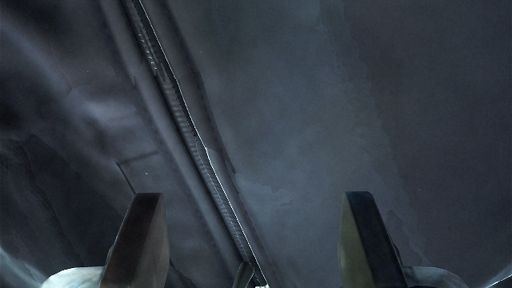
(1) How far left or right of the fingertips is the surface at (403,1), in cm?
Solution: Right: 4.6 cm.
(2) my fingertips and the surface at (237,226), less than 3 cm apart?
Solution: No.
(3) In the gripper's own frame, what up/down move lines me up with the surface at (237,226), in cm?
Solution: Down: 3.8 cm.
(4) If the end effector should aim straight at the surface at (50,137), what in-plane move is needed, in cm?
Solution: Left: 6.8 cm, up: 0.3 cm.
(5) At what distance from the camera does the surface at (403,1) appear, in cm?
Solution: About 15.7 cm.
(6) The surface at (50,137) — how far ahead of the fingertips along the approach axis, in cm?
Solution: About 4.4 cm.
